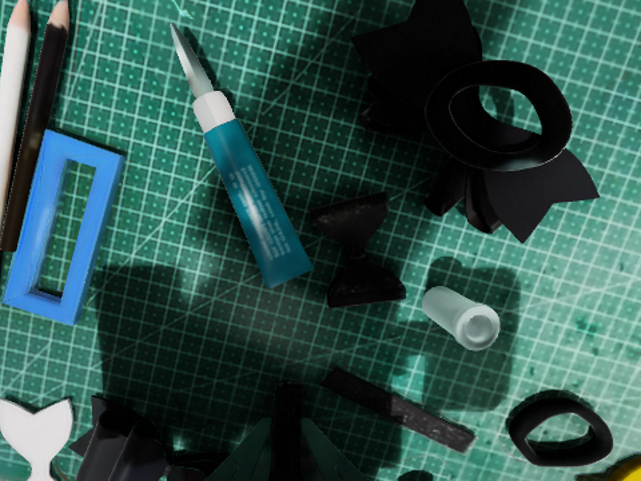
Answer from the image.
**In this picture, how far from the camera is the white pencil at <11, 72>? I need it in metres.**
0.099 m

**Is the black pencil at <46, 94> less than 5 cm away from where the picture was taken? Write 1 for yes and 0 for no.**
0

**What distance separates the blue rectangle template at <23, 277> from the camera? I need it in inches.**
4.4 in

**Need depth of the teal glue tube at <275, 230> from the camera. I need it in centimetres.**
12.2 cm

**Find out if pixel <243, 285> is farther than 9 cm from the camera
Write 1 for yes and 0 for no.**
1

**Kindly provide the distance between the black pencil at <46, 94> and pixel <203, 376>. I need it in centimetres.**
14.0 cm

